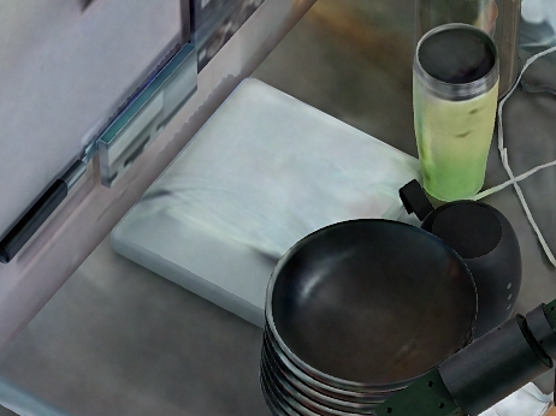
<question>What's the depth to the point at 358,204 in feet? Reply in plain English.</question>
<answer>From the lens, the point at 358,204 is about 15.2 ft away.</answer>
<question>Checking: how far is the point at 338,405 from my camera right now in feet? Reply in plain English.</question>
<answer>The z-distance from the camera to the point at 338,405 is 14.2 ft.</answer>
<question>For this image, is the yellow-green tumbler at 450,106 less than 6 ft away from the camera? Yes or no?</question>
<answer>No.</answer>
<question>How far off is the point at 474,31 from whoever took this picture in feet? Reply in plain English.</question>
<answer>The distance between the camera and the point at 474,31 comes out to 15.0 ft.</answer>
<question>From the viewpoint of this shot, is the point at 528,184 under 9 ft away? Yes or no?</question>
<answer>No.</answer>
